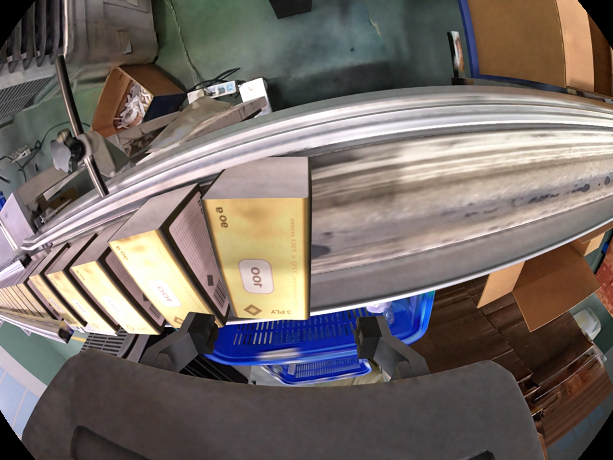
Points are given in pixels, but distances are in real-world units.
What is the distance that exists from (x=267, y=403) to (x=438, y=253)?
0.25 m

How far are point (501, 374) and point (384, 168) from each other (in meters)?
0.18

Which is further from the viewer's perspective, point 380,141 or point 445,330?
point 445,330

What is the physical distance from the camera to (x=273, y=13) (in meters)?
0.72

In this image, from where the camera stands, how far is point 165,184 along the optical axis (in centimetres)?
16.7

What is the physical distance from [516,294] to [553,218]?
0.31 m

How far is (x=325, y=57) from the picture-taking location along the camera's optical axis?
83.0 cm

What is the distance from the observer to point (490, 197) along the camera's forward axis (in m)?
0.22

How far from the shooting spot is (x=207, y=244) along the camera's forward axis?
0.705 feet

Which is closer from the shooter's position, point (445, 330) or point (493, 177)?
point (493, 177)

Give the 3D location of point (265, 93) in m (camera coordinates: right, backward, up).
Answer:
(-0.153, -0.800, 0.505)

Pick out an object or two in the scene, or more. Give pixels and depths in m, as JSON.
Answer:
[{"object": "clamp", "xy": [68, 158], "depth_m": 0.136}, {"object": "blue basket", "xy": [241, 355], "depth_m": 0.732}, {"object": "gold box", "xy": [272, 203], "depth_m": 0.140}]

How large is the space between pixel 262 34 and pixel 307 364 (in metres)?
2.15

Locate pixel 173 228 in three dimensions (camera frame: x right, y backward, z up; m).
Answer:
(-0.100, -0.167, 0.001)

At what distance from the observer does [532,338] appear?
2.737 feet

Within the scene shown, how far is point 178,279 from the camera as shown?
0.18 meters

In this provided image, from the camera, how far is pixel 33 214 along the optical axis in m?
0.26

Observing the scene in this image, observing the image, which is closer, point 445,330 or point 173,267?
point 173,267
